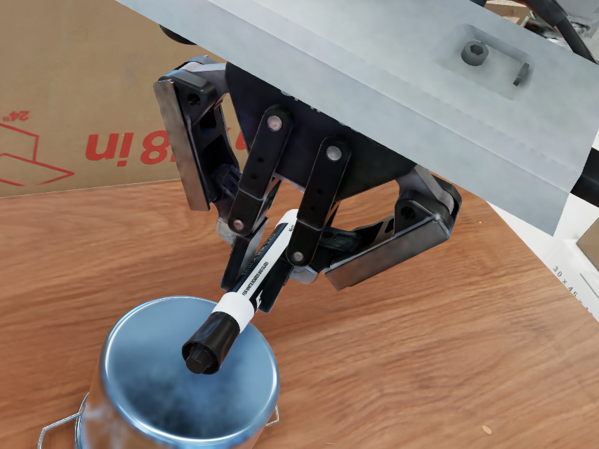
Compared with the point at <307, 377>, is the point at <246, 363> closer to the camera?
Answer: yes
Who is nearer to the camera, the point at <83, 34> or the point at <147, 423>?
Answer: point at <147, 423>
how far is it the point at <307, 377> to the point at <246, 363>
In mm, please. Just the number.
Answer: 105
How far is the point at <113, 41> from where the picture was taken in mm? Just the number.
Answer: 427
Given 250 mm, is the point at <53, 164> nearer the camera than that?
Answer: no
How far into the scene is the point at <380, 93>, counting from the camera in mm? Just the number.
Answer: 152
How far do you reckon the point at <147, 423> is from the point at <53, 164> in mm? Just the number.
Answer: 238
